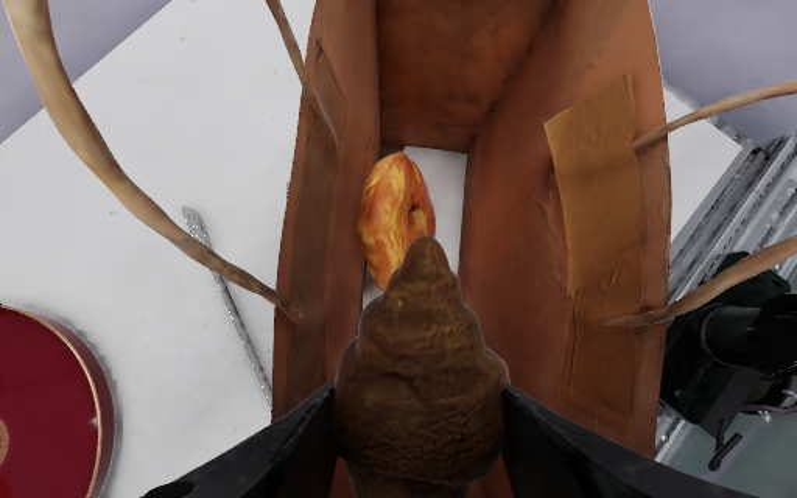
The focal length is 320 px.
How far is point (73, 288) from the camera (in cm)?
37.2
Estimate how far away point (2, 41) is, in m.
0.36
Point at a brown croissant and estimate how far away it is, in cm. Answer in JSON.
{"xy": [399, 377], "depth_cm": 10.1}
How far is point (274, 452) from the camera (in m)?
0.06
